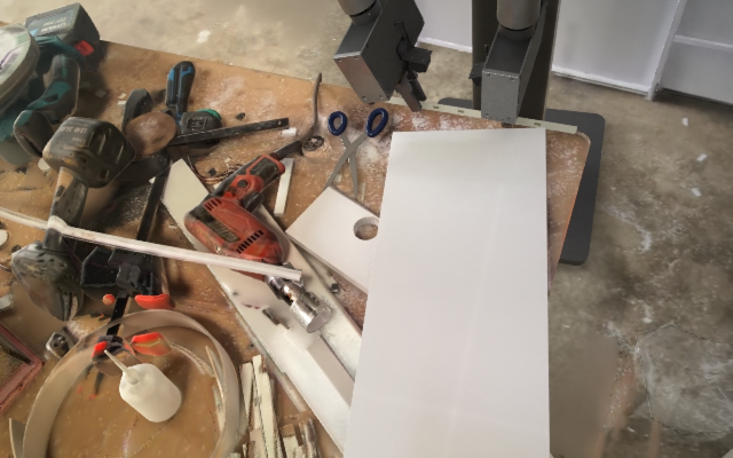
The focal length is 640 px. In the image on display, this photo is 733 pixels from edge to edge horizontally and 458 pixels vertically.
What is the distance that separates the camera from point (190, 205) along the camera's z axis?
902mm

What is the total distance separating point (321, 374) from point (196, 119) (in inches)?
17.55

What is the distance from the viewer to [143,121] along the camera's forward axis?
961 mm

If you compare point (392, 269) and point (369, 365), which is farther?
point (392, 269)

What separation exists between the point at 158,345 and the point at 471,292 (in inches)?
14.83

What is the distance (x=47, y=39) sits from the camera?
103.1 centimetres

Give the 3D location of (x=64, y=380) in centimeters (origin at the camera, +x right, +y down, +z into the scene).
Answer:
(-37.7, 19.0, 79.4)

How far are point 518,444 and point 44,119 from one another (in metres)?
0.756

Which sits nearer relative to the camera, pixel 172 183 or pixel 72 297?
pixel 72 297

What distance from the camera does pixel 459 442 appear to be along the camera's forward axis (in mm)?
625

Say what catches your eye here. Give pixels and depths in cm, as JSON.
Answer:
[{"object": "off-white trim strip", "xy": [556, 125], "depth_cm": 87.4}, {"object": "large white board", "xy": [480, 268], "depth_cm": 71.8}, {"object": "translucent offcut", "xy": [667, 352], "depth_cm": 148.2}, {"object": "off-white circular band", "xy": [34, 443], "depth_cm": 74.8}]

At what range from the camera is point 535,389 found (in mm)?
636

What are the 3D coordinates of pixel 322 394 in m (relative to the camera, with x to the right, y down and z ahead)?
(-0.051, 0.190, 0.731)

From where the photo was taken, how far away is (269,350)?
780 millimetres

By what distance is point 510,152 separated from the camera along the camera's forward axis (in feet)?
2.596

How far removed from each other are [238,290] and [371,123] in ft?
1.041

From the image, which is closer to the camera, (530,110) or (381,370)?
(381,370)

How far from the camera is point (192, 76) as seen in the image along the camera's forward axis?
1047 mm
